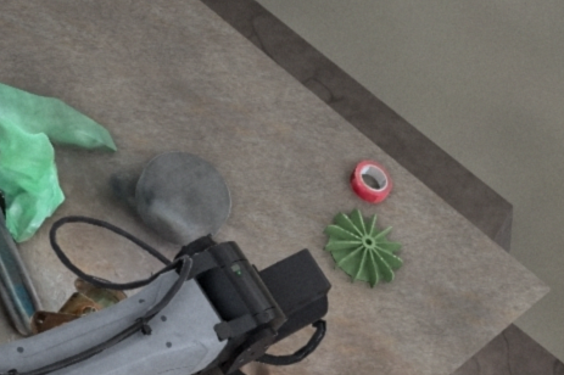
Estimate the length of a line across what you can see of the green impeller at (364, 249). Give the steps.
Real size ≈ 9.7 cm
Edge pixels: (333, 225), (393, 272)
Size in pixels = √((393 − 333)² + (272 − 225)²) = 76 px
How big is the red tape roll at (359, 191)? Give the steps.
Real size ≈ 5.5 cm
Edge pixels: (354, 169), (387, 194)
Size in pixels = √((387 − 354)² + (194 − 169)²) = 41 px
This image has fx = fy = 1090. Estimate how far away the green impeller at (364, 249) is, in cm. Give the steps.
Distance from the camera = focal length × real size / size in pixels = 1090 × 9.7 / 76 = 139.1 cm
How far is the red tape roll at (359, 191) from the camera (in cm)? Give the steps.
Distance from the camera = focal length × real size / size in pixels = 1090 × 5.5 / 41 = 146.2 cm
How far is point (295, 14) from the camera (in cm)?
249.4
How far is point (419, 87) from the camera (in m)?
2.464
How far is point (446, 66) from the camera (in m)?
2.393
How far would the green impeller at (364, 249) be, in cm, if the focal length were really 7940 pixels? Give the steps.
Distance from the camera = focal length × real size / size in pixels = 7940 × 9.7 / 76 = 1013.4 cm
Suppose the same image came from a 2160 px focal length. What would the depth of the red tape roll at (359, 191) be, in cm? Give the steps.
Distance from the camera = focal length × real size / size in pixels = 2160 × 5.5 / 41 = 289.8 cm
